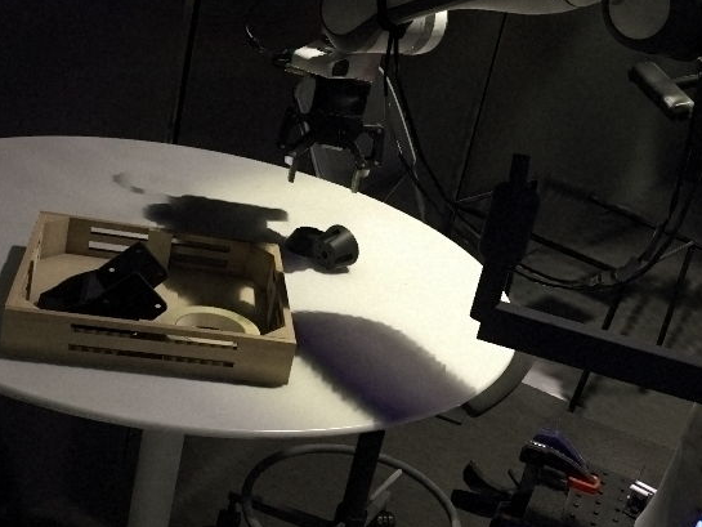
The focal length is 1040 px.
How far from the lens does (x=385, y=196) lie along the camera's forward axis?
2.381 metres

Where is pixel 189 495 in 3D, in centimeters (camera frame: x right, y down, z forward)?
(-41.2, 59.4, 272.0)

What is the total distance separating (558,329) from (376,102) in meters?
1.580

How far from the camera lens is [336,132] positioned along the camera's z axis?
1458 millimetres

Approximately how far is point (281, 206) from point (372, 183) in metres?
0.507

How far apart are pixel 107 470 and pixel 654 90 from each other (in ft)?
5.972

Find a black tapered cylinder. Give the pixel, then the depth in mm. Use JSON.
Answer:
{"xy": [343, 242], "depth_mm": 1457}

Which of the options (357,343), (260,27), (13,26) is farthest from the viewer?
(260,27)

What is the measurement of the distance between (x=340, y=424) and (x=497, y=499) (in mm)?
402

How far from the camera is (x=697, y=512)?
3.657 feet

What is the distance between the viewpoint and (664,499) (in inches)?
45.71

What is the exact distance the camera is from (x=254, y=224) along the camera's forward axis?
1.577 meters

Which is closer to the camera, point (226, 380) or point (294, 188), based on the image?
point (226, 380)

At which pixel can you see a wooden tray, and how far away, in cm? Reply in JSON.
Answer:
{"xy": [254, 297], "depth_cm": 133.9}

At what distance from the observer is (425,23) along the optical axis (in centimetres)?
131.0

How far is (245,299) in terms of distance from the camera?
1326 mm

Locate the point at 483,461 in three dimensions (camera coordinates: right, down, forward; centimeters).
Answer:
(40.3, 60.2, 316.4)

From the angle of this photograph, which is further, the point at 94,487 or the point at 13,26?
the point at 94,487

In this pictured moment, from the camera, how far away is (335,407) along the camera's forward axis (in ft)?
3.701
